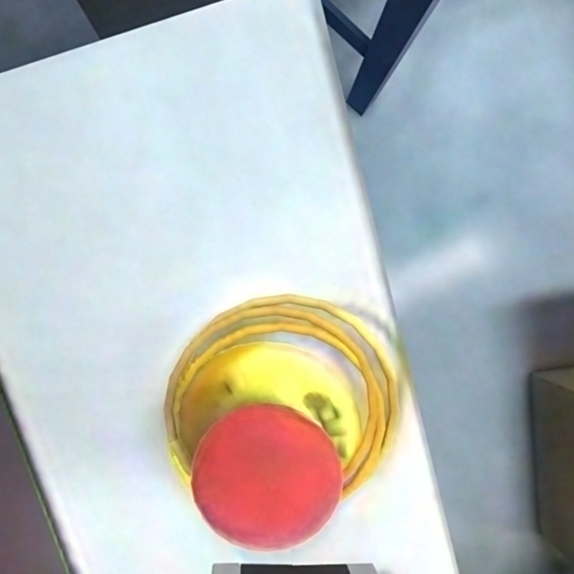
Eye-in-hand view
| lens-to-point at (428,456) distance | 18.0 cm. |
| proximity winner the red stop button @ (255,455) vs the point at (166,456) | The red stop button @ (255,455). |
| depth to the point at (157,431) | 17.0 cm. |
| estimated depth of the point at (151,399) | 17.0 cm. |
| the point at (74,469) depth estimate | 16.8 cm. |
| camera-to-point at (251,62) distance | 16.7 cm. |
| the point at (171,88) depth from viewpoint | 16.5 cm. |
